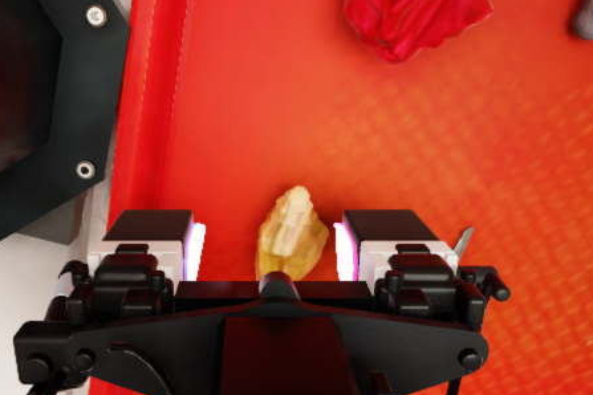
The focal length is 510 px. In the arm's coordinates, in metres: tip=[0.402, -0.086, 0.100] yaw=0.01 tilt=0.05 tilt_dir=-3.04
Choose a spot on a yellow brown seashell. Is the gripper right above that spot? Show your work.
Yellow brown seashell: at (305, 236)
Going straight down, the gripper lands at: (270, 226)
Error right in the picture ≈ 0.015 m
Error up in the picture ≈ -0.003 m
Picture right, in the arm's axes = (cos(yaw), sin(yaw)) = (cos(0.01), sin(0.01)) = (1.000, 0.010)
Picture up, in the arm's axes = (-sin(yaw), cos(yaw)) = (-0.010, 1.000)
Move = error right × picture right + error up × picture up = 0.015 × (1.000, 0.010) + (-0.003) × (-0.010, 1.000) = (0.015, -0.003) m
Goal = tip + move = (0.402, -0.086) + (0.015, -0.003) = (0.417, -0.089) m
Length of the move = √(0.015² + (-0.003)²) = 0.015 m
Lined up (within 0.02 m)? 0.015 < 0.02, so yes
